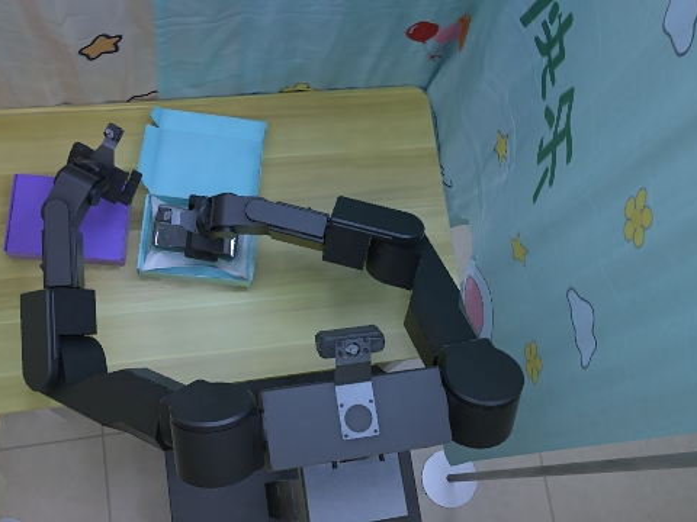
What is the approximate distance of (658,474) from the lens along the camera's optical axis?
2594 millimetres

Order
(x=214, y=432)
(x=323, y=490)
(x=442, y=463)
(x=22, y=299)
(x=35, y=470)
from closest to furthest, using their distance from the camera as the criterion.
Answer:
(x=214, y=432) < (x=323, y=490) < (x=22, y=299) < (x=35, y=470) < (x=442, y=463)

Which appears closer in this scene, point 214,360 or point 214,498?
point 214,360

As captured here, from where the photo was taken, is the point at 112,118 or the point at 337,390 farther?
the point at 112,118

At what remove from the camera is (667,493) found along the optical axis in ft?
8.476

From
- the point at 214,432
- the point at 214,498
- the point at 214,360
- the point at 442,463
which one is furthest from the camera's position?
the point at 442,463

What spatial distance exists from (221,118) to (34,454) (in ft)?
3.603

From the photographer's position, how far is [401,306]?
5.996 feet

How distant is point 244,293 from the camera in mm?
1783

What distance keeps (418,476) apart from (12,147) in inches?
54.84

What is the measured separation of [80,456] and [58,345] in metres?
1.024

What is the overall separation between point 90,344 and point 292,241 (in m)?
0.398

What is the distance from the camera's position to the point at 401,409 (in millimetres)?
1269

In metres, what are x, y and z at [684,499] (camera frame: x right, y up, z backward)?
(0.971, -0.690, -2.587)

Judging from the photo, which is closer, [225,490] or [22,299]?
[22,299]

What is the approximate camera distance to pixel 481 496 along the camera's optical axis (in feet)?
8.189

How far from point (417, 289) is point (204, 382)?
38.9cm

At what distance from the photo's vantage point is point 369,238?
1.557 m

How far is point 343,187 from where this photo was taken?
187.4 cm

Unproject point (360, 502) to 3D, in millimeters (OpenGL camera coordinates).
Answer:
(19, -364, -1341)

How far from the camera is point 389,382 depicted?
1.276 meters

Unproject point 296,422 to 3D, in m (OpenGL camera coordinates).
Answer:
(-0.072, -0.226, -1.241)

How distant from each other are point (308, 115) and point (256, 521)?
98.5cm
